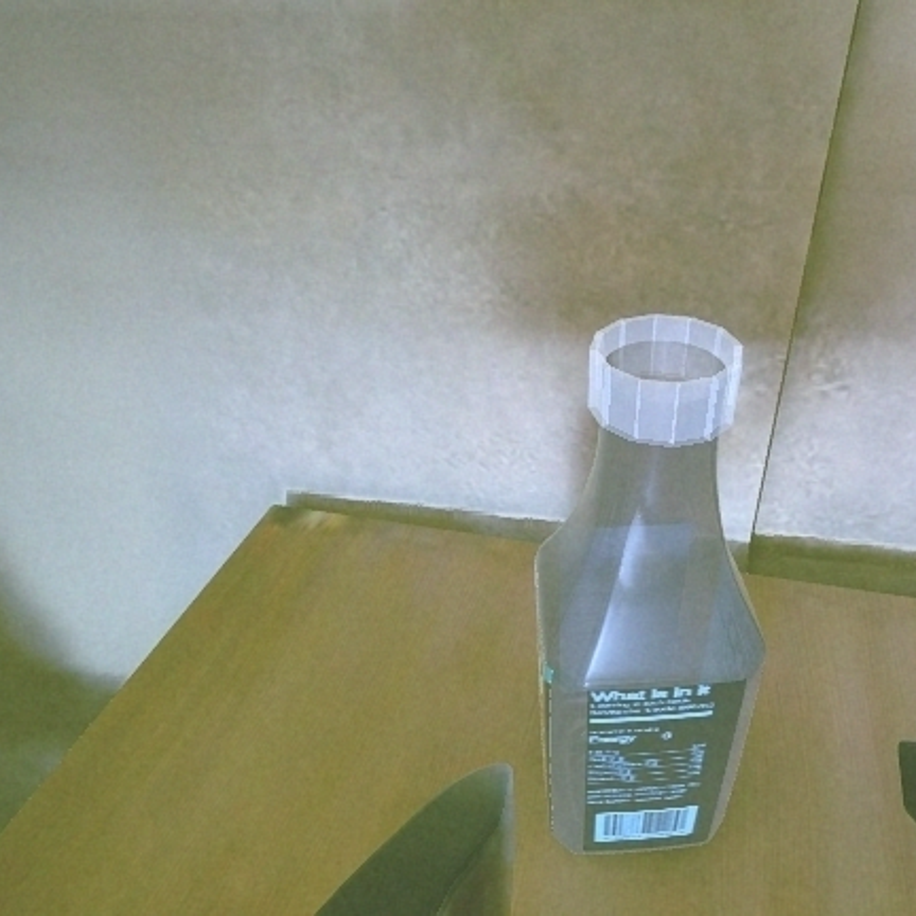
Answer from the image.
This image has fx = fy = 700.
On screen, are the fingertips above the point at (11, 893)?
Yes.
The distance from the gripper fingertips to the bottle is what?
56 millimeters in a straight line.
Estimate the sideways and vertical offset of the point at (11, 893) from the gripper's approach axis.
It's 219 millimeters left and 80 millimeters down.
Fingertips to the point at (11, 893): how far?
The point at (11, 893) is 262 millimeters away.
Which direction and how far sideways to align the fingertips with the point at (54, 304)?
Maybe 293 millimeters left.
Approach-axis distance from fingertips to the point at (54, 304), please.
236 millimeters from the fingertips.
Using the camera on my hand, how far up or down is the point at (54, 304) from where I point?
Moving 167 millimeters up aligns it.
